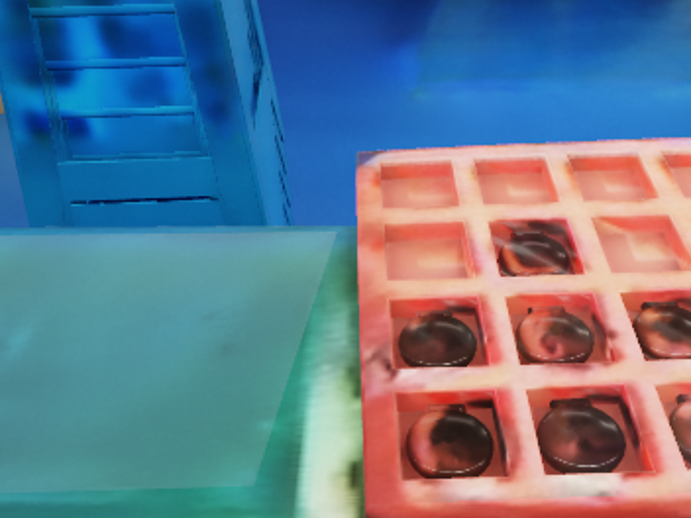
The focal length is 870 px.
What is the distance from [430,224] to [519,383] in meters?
0.145

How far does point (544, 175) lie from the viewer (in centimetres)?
61.4

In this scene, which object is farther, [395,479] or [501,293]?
[501,293]

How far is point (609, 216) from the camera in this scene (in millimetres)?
558

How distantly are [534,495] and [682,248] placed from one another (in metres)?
0.218

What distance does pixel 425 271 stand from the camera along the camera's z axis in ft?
1.793

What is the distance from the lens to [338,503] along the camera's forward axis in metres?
0.435

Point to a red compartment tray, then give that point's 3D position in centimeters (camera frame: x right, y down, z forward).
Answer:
(686, 214), at (22.1, -2.9, 55.4)

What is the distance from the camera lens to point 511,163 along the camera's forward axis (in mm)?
618

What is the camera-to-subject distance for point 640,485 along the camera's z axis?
0.400 metres

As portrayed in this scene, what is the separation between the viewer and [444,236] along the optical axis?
0.567 meters

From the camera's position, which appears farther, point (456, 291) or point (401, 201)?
point (401, 201)

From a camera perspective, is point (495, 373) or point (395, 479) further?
point (495, 373)

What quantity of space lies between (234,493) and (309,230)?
0.216 meters

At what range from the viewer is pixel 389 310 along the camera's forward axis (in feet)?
1.638

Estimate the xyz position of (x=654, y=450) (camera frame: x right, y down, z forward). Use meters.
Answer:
(0.150, 0.093, 0.415)

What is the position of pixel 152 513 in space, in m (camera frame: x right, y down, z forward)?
(-0.096, 0.126, 0.437)

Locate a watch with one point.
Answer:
(587, 444)

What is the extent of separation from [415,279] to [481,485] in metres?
0.149
